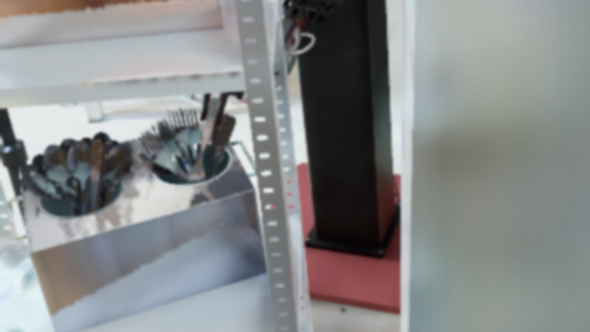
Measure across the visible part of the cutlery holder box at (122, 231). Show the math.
True size: about 30.8 cm
Edges: (29, 254), (256, 198)
Size in pixels = sqrt((256 - 29)^2 + (254 - 198)^2) = 234 px
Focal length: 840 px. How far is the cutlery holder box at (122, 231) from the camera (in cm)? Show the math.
Depth = focal length * true size / size in pixels = 840 * 30.8 / 234 = 110.6 cm
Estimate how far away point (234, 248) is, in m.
1.236
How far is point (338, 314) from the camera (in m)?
1.795
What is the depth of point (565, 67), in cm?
108.1
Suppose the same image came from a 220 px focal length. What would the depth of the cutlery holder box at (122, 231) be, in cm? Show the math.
Depth = focal length * true size / size in pixels = 220 * 30.8 / 234 = 29.0 cm
